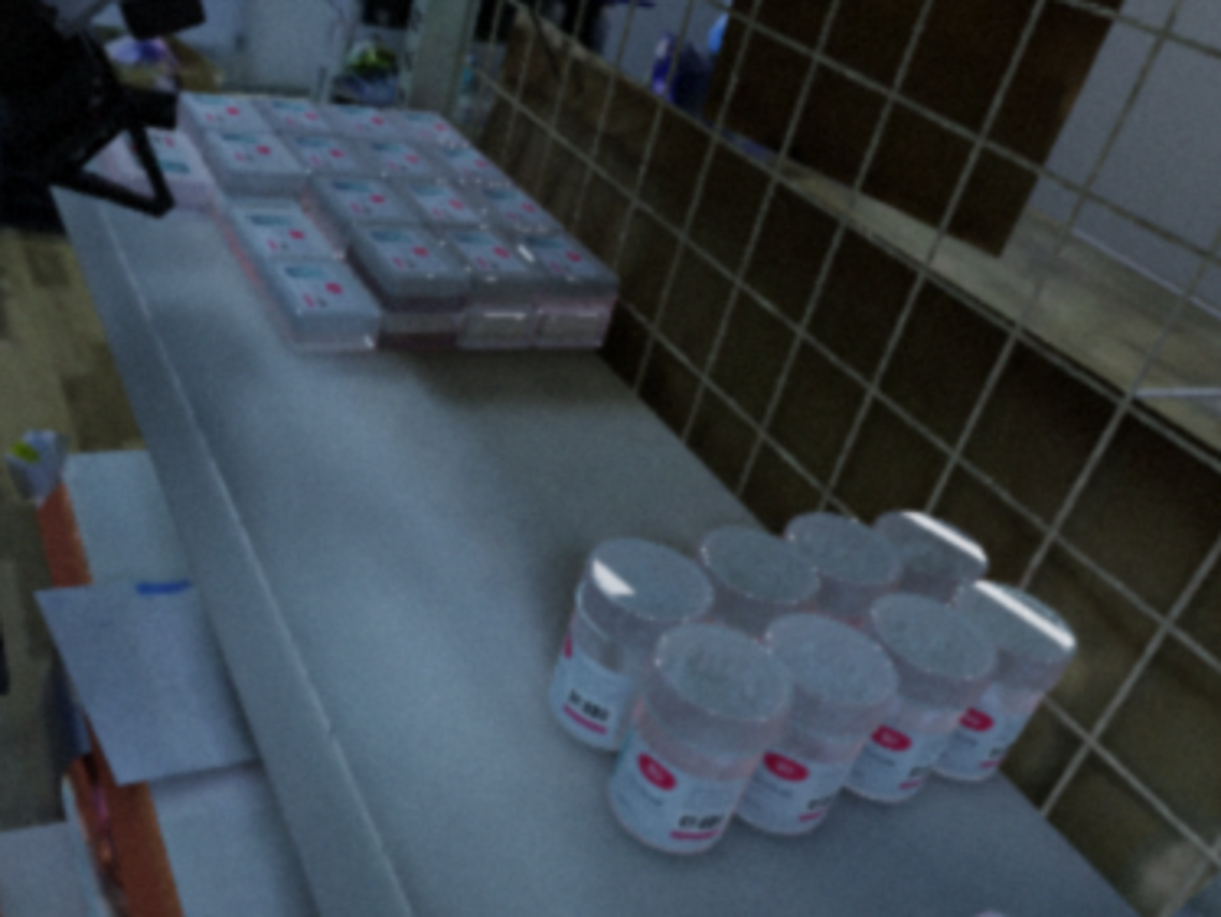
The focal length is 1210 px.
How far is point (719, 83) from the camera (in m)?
0.747
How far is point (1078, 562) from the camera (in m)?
0.539
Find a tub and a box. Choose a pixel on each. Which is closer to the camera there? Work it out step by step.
Tub: at (693, 794), depth ≈ 44.7 cm
Box: at (334, 200), depth ≈ 82.5 cm
Compare the depths: 44.7 < 82.5
Answer: tub
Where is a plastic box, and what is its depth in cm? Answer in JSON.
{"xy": [171, 158], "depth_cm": 73.9}
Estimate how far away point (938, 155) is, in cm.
60.7
